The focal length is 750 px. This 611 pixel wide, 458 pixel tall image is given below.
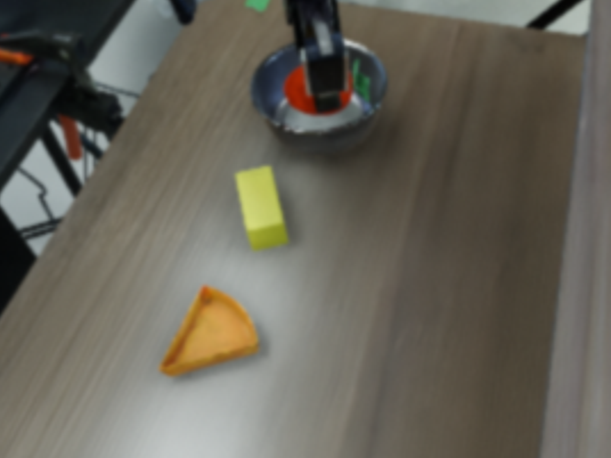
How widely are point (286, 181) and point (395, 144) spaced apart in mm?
102

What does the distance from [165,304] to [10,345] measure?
113mm

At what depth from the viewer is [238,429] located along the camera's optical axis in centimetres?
53.3

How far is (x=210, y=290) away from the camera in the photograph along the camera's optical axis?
1.902 feet

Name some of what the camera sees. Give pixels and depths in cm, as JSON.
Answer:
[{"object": "yellow block", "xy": [258, 233], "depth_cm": 59.7}, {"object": "tomato", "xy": [292, 90], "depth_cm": 60.8}]

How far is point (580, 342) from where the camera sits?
0.399m

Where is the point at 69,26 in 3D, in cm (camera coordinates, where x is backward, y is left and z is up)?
(-79.5, 24.0, 21.1)

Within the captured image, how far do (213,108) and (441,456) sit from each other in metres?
0.380

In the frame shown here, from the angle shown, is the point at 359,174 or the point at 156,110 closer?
the point at 359,174

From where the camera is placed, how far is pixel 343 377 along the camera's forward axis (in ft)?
1.787

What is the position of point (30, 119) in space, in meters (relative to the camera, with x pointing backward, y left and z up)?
(-0.721, 0.249, 0.103)

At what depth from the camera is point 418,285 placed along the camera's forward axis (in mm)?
579

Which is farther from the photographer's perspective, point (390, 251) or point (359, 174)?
point (359, 174)

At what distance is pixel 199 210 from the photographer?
0.645 metres

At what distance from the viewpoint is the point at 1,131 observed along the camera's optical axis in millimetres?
717

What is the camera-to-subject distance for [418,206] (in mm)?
622

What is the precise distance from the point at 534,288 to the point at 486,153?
13.8 centimetres
